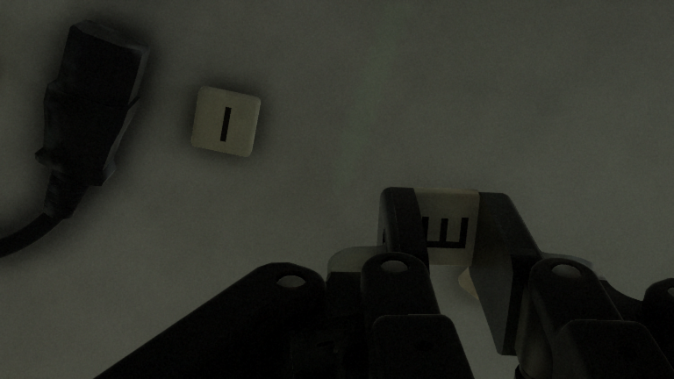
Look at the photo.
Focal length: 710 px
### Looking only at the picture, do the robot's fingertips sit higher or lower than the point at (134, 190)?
In the picture, the robot's fingertips appear lower than the point at (134, 190).

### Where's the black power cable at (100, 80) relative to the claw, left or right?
Compared with the jaws, the black power cable is off to the left.

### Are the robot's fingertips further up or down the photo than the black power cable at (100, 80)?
In the photo, the robot's fingertips appear further down.

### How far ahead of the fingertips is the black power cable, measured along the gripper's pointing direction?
In the pointing direction, the distance still to close between the jaws and the black power cable is 1.6 inches.

